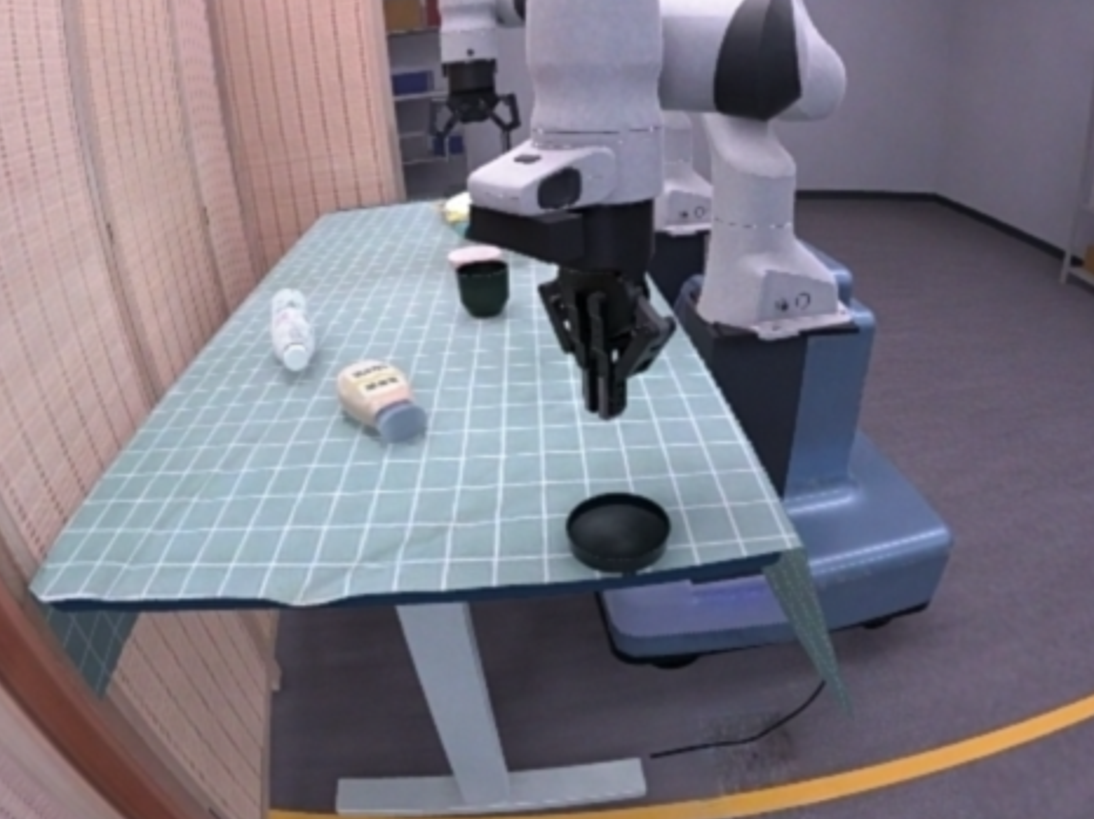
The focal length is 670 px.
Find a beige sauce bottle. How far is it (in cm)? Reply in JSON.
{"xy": [369, 395], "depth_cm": 67.2}
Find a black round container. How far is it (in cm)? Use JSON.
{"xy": [487, 278], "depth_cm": 88.5}
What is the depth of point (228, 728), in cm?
92.0
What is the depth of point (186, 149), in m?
1.113
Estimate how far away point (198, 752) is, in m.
0.778
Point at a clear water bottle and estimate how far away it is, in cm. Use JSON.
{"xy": [287, 327], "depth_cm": 79.6}
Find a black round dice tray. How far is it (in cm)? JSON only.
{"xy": [609, 519], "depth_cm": 54.5}
